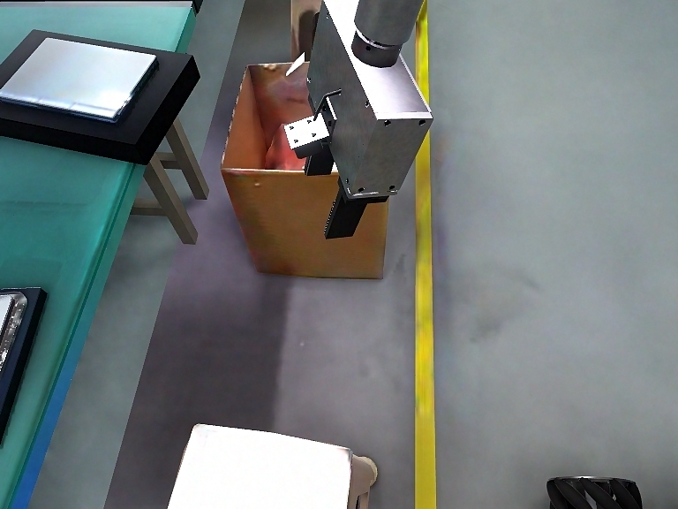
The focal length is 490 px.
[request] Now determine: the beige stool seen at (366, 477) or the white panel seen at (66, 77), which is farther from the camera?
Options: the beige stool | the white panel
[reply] the beige stool
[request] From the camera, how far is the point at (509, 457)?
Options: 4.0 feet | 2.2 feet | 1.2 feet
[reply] 4.0 feet
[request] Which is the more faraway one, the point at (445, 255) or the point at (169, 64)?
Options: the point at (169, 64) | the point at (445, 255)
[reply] the point at (445, 255)
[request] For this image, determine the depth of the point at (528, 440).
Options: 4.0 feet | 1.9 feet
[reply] 4.0 feet
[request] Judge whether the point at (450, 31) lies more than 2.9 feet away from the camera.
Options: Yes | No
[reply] Yes
